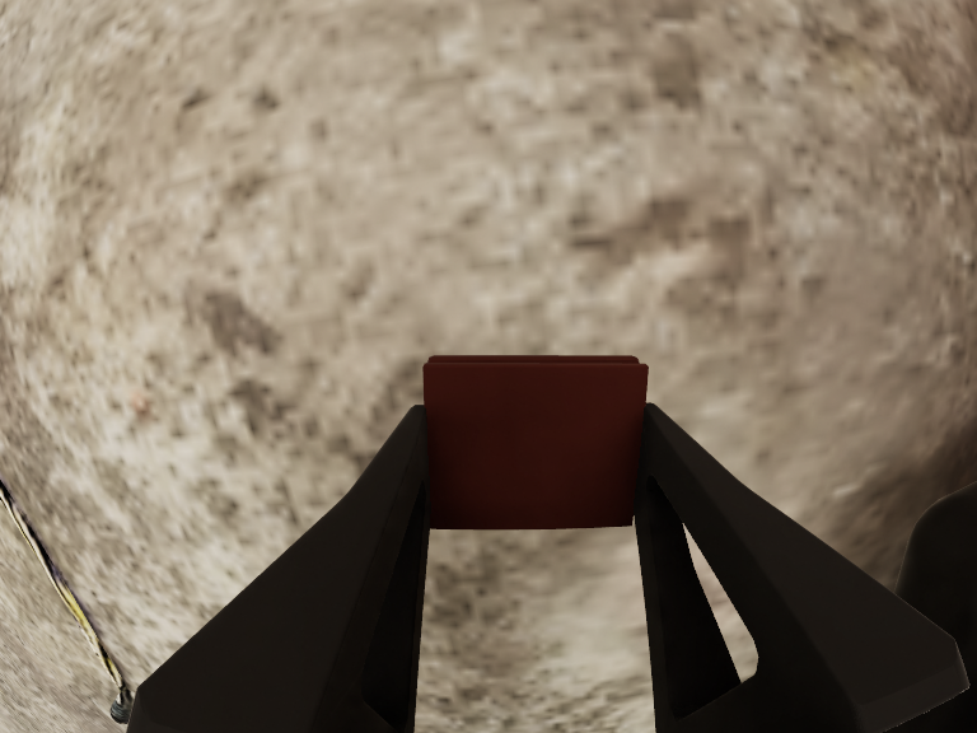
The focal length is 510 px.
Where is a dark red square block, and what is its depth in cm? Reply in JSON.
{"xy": [585, 428], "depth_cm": 9.9}
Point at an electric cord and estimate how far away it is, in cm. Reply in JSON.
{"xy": [124, 710], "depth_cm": 22.1}
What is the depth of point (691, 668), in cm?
7.8
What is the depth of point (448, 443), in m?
0.10
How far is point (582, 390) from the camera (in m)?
0.10
